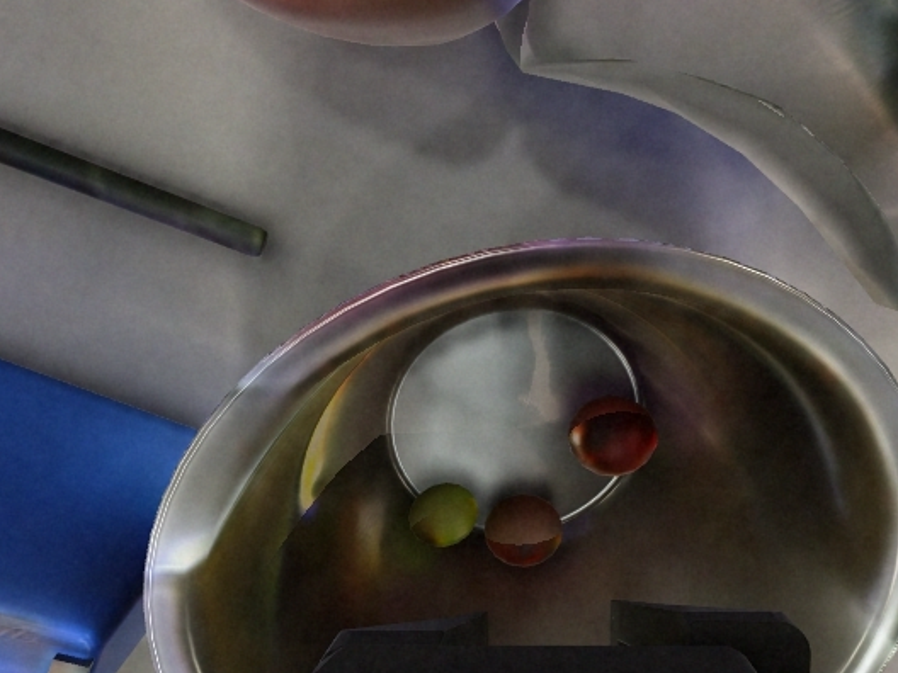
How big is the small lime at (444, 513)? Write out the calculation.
Real span ≈ 2.5 cm
Edges: (415, 533), (472, 495)
Span in pixels = √((472 - 415)² + (533 - 495)²) = 69 px
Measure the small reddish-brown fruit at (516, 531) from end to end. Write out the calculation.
Real span ≈ 2.9 cm
Edges: (485, 531), (562, 531)
Span in pixels = 562 - 485 = 77 px
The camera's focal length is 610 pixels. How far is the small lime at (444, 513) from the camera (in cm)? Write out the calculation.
Depth = focal length × real span / span in pixels = 610 × 2.5 / 69 = 22.1 cm
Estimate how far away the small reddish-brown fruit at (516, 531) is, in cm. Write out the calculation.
Depth = focal length × real span / span in pixels = 610 × 2.9 / 77 = 23.0 cm
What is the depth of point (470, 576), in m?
0.238
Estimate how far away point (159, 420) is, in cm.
21.3
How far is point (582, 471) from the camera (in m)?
0.246
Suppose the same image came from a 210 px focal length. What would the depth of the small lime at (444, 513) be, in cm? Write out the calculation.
Depth = focal length × real span / span in pixels = 210 × 2.5 / 69 = 7.6 cm
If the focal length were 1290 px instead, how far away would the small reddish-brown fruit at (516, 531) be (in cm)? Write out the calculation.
Depth = focal length × real span / span in pixels = 1290 × 2.9 / 77 = 48.6 cm
